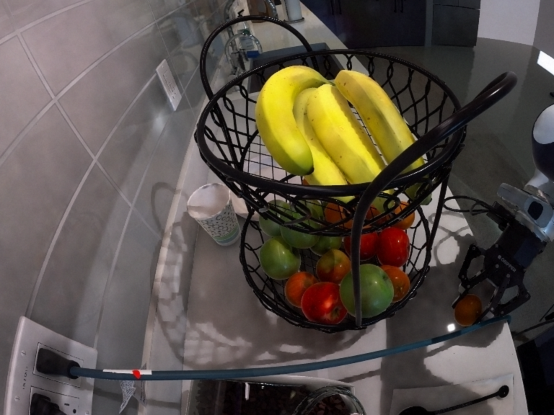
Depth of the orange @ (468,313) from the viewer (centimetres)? Depth: 32.9cm.
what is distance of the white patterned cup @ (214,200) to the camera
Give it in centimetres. The depth is 55.1cm.
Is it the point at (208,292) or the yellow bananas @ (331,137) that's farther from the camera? The farther one is the point at (208,292).
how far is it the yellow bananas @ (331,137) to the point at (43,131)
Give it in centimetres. About 31.2cm, straight-line.
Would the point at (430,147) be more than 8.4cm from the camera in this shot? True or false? true
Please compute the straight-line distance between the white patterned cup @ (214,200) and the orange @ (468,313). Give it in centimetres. 51.1cm or so.
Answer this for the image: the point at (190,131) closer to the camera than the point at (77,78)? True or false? false
